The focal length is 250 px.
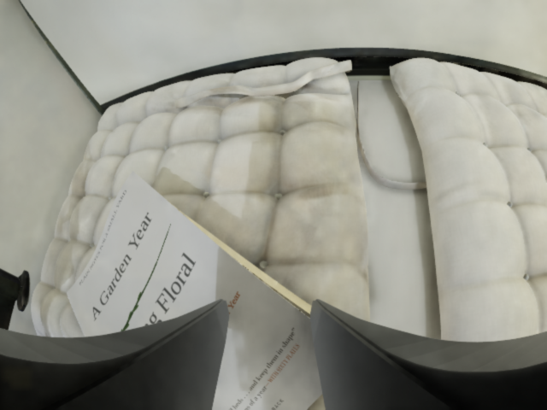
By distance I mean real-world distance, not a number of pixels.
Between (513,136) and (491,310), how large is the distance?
0.601 feet

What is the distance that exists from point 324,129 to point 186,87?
20.1 cm

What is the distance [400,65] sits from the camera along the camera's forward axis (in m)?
0.243

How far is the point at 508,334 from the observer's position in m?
0.091

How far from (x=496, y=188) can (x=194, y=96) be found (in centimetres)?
33.3

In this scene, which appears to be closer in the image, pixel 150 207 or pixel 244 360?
pixel 244 360

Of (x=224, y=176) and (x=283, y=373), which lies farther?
(x=224, y=176)

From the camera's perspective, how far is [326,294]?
0.139m

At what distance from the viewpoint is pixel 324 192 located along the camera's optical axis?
7.14 inches

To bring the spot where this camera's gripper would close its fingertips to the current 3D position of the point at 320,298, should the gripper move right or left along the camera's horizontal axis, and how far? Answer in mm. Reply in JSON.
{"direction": "right", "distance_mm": 30}

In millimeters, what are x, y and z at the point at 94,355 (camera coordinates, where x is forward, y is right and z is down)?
(23, -25, 21)

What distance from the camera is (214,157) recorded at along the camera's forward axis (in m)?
0.229

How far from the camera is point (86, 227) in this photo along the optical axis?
0.742ft

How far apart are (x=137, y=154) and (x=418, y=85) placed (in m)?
0.334

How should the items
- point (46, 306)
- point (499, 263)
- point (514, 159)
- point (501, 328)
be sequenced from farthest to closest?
1. point (46, 306)
2. point (514, 159)
3. point (499, 263)
4. point (501, 328)

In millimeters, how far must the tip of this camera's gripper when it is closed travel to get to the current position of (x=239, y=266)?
36

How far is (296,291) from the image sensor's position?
145mm

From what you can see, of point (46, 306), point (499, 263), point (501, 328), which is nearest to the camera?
point (501, 328)

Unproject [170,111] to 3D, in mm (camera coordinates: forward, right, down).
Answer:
(292, -138, -125)

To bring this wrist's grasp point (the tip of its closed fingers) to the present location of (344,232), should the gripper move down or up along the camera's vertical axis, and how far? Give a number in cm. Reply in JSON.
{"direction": "up", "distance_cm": 2.4}

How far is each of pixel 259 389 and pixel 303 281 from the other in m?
0.071

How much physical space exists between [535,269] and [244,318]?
22.5 centimetres

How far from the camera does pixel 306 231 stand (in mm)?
172

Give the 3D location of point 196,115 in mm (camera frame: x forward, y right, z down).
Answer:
(247, -84, -97)

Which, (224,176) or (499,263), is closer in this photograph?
(499,263)

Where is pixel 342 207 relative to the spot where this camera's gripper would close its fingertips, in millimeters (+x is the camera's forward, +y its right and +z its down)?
(76, 51, -41)

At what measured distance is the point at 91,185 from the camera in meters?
0.255
